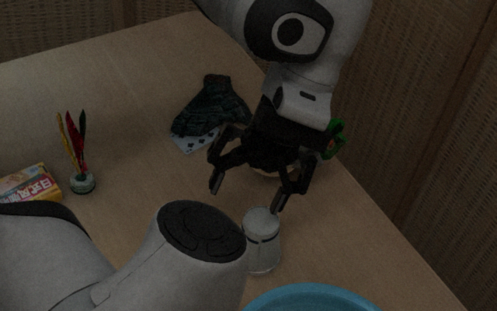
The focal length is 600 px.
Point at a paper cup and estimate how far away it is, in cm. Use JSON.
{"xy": [258, 215], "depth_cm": 89.4}
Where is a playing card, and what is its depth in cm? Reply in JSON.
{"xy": [187, 147], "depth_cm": 108.4}
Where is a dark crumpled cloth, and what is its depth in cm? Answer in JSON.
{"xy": [221, 92], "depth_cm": 116.2}
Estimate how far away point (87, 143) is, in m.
1.07
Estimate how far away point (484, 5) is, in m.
1.10
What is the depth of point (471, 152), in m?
1.26
